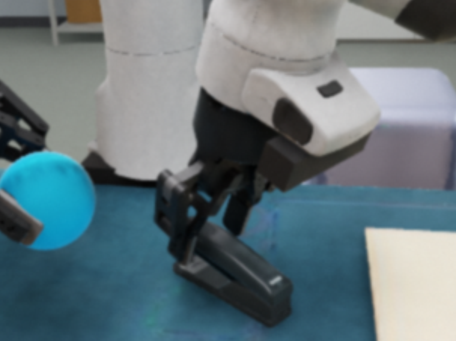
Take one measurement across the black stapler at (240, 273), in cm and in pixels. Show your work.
Actual span ≈ 5.1 cm
Edges: (224, 301), (254, 250)
Span in the image = √((254 - 224)² + (301 - 250)²) = 59 px
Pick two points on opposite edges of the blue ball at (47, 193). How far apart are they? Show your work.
Actual span ≈ 6.6 cm
Edges: (26, 154), (74, 240)
Span in the image = √((74 - 26)² + (240 - 154)²) = 98 px
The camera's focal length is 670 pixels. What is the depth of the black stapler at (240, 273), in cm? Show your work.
Depth = focal length · actual span / span in the image = 670 · 5.1 / 59 = 57.9 cm
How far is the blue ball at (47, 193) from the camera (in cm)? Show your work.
Depth = focal length · actual span / span in the image = 670 · 6.6 / 98 = 45.1 cm
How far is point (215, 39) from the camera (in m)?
0.435
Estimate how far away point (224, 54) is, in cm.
43.2
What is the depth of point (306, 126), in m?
0.416
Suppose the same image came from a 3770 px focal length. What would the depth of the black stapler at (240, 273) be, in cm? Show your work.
Depth = focal length · actual span / span in the image = 3770 · 5.1 / 59 = 325.9 cm
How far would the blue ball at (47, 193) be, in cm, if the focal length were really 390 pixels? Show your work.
Depth = focal length · actual span / span in the image = 390 · 6.6 / 98 = 26.3 cm
